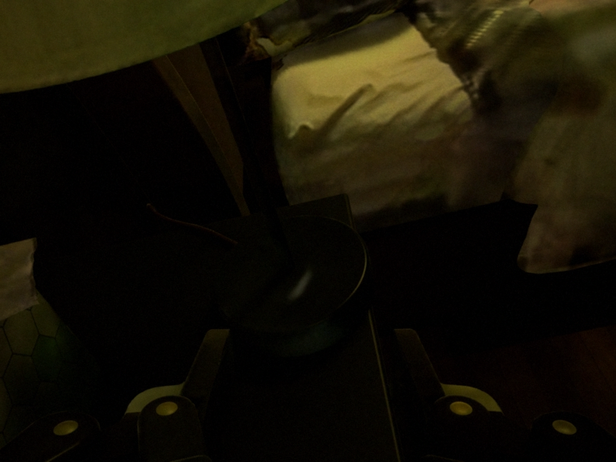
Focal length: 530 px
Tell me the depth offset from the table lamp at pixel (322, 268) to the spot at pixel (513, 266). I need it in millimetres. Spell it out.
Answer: three hundred ninety-eight millimetres
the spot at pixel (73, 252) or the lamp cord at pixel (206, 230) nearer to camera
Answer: the lamp cord at pixel (206, 230)
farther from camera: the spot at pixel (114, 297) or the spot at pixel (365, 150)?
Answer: the spot at pixel (365, 150)
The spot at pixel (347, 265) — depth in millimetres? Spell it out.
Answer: three hundred seventy-five millimetres
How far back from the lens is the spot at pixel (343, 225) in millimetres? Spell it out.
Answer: four hundred seven millimetres
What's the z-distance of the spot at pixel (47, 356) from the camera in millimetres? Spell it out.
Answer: three hundred thirty-five millimetres
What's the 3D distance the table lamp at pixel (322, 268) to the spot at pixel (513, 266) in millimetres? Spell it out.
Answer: four hundred ninety-five millimetres
